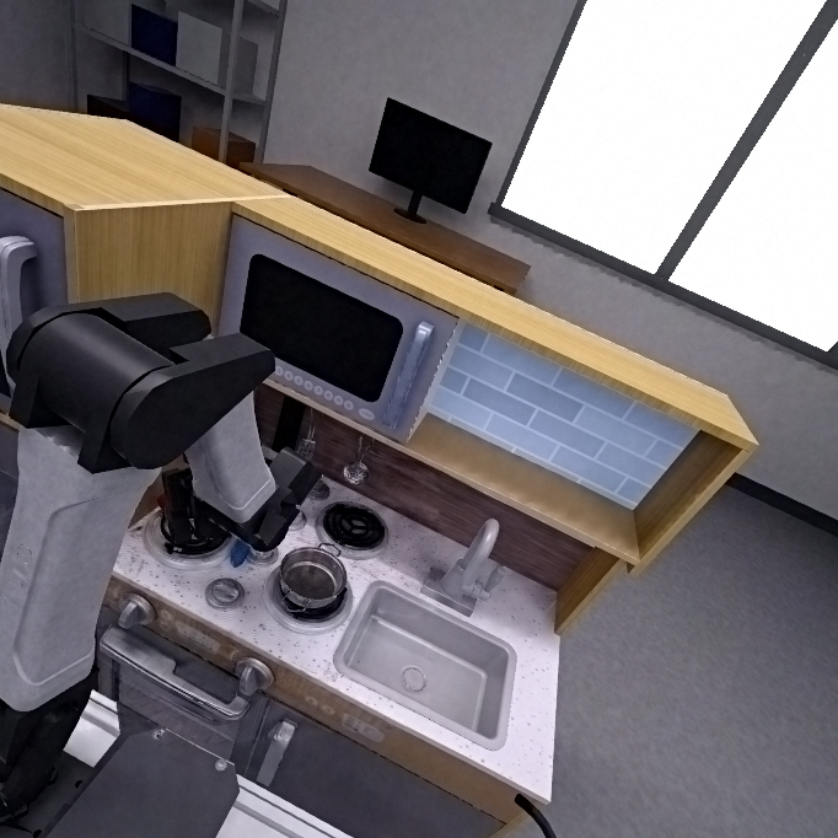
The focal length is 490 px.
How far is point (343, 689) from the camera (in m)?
0.652
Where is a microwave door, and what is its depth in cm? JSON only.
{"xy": [376, 364], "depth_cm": 66.5}
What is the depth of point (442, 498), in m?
0.917
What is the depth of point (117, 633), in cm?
73.9
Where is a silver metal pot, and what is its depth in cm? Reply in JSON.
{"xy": [307, 568], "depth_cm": 76.1}
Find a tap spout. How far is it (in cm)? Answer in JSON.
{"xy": [477, 552], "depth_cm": 68.9}
